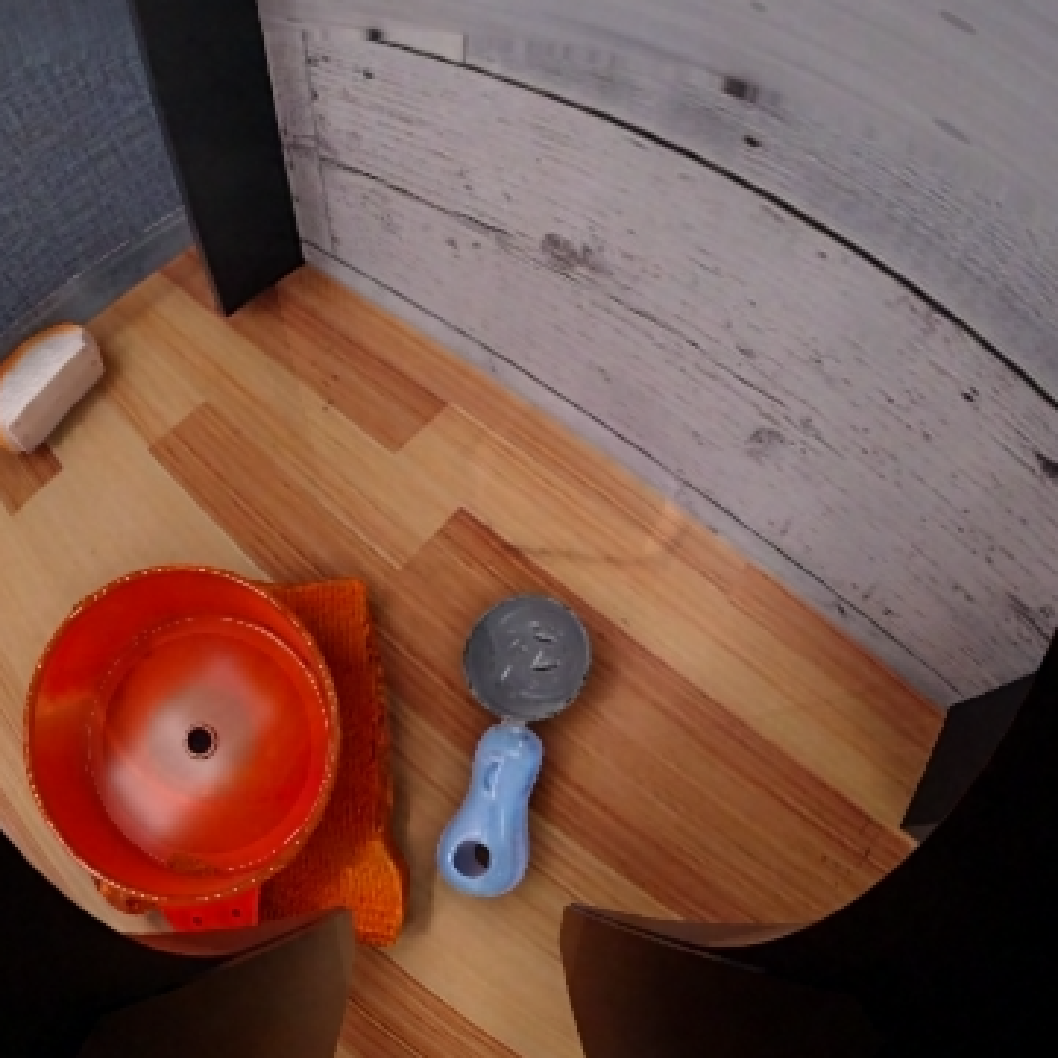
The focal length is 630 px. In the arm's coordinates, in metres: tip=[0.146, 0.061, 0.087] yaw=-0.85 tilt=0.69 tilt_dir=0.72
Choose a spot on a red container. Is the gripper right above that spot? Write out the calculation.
Red container: at (235, 740)
Where the gripper would land: (453, 890)
Gap right in the picture ≈ -0.061 m
Gap up in the picture ≈ 0.041 m
Picture right, in the arm's axes = (cos(yaw), sin(yaw)) = (cos(-0.85), sin(-0.85)) = (0.660, -0.751)
Picture up, in the arm's axes = (-sin(yaw), cos(yaw)) = (0.751, 0.660)
Move = gap right · picture right + gap up · picture up = -0.061 · (0.660, -0.751) + 0.041 · (0.751, 0.660) = (-0.009, 0.073) m
Target = tip + move = (0.146, 0.061) + (-0.009, 0.073) = (0.137, 0.134) m
Length of the move = √((-0.009)² + 0.073²) = 0.074 m
Lined up (within 0.02 m)? 0.074 ≥ 0.02, so no
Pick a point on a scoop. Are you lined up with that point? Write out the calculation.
Scoop: at (526, 637)
Where the gripper would land: (453, 890)
Gap right in the picture ≈ 0.022 m
Gap up in the picture ≈ 0.075 m
Picture right, in the arm's axes = (cos(yaw), sin(yaw)) = (cos(-0.85), sin(-0.85)) = (0.660, -0.751)
Picture up, in the arm's axes = (-sin(yaw), cos(yaw)) = (0.751, 0.660)
Move = gap right · picture right + gap up · picture up = 0.022 · (0.660, -0.751) + 0.075 · (0.751, 0.660) = (0.071, 0.033) m
Target = tip + move = (0.146, 0.061) + (0.071, 0.033) = (0.217, 0.094) m
Length of the move = √(0.071² + 0.033²) = 0.078 m
Lined up (within 0.02 m)? 0.078 ≥ 0.02, so no
